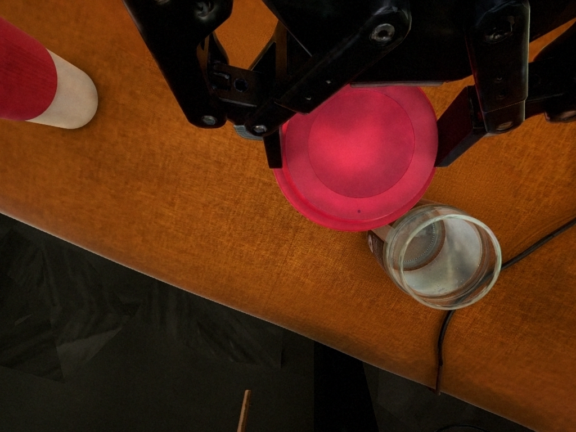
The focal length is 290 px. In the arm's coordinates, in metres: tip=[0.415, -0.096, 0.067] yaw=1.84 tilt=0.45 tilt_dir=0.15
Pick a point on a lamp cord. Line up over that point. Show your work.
Lamp cord: pixel (513, 260)
Where the gripper would land: (332, 160)
Gap right in the picture ≈ 0.192 m
Gap up in the picture ≈ -0.106 m
Picture right, in the arm's axes = (cos(yaw), sin(yaw)) = (cos(1.84), sin(1.84)) = (-0.266, 0.964)
Picture up, in the arm's axes = (-sin(yaw), cos(yaw)) = (-0.964, -0.266)
Move = gap right × picture right + gap up × picture up = 0.192 × (-0.266, 0.964) + (-0.106) × (-0.964, -0.266) = (0.051, 0.213) m
Goal = tip + move = (0.415, -0.096) + (0.051, 0.213) = (0.466, 0.117) m
Distance to move = √(0.051² + 0.213²) = 0.219 m
Lined up before the move (within 0.02 m)? 0.219 ≥ 0.02, so no
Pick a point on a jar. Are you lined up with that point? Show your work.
Jar: pixel (455, 271)
Where the gripper would land: (332, 160)
Gap right in the picture ≈ 0.115 m
Gap up in the picture ≈ -0.105 m
Picture right, in the arm's axes = (cos(yaw), sin(yaw)) = (cos(1.84), sin(1.84)) = (-0.266, 0.964)
Picture up, in the arm's axes = (-sin(yaw), cos(yaw)) = (-0.964, -0.266)
Move = gap right × picture right + gap up × picture up = 0.115 × (-0.266, 0.964) + (-0.105) × (-0.964, -0.266) = (0.071, 0.139) m
Goal = tip + move = (0.415, -0.096) + (0.071, 0.139) = (0.486, 0.043) m
Distance to move = √(0.071² + 0.139²) = 0.156 m
Lined up (within 0.02 m)? 0.156 ≥ 0.02, so no
